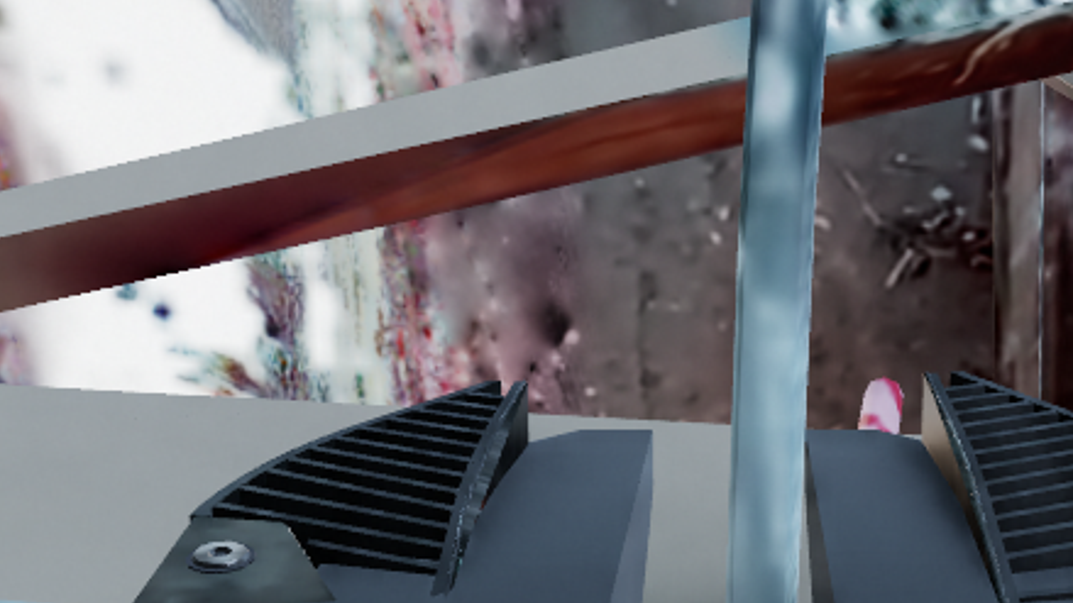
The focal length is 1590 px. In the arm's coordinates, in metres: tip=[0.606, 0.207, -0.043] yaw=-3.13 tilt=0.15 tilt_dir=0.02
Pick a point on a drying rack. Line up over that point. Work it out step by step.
Drying rack: pixel (311, 174)
Spot straight below the gripper: (753, 404)
Gap right in the image ≈ -0.116 m
Gap up in the image ≈ 0.000 m
Image right, in the arm's axes = (cos(yaw), sin(yaw)) = (cos(-3.13), sin(-3.13)) = (-1.000, -0.012)
Image up, in the arm's axes = (-sin(yaw), cos(yaw)) = (0.012, -1.000)
Move = gap right × image right + gap up × image up = -0.116 × (-1.000, -0.012) + 0.000 × (0.012, -1.000) = (0.116, 0.001) m
New position = tip + move = (0.606, 0.207) + (0.116, 0.001) = (0.722, 0.208) m
Distance to move = √(0.116² + 0.001²) = 0.116 m
Lined up before moving (within 0.02 m)? 0.116 ≥ 0.02, so no
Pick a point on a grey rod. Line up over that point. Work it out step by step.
Grey rod: pixel (790, 84)
Spot straight below the gripper: (753, 404)
Gap right in the image ≈ 0.004 m
Gap up in the image ≈ 0.043 m
Image right, in the arm's axes = (cos(yaw), sin(yaw)) = (cos(-3.13), sin(-3.13)) = (-1.000, -0.012)
Image up, in the arm's axes = (-sin(yaw), cos(yaw)) = (0.012, -1.000)
Move = gap right × image right + gap up × image up = 0.004 × (-1.000, -0.012) + 0.043 × (0.012, -1.000) = (-0.003, -0.043) m
New position = tip + move = (0.606, 0.207) + (-0.003, -0.043) = (0.603, 0.164) m
Distance to move = √((-0.003)² + (-0.043)²) = 0.043 m
Lined up before moving (within 0.02 m)? 0.043 ≥ 0.02, so no
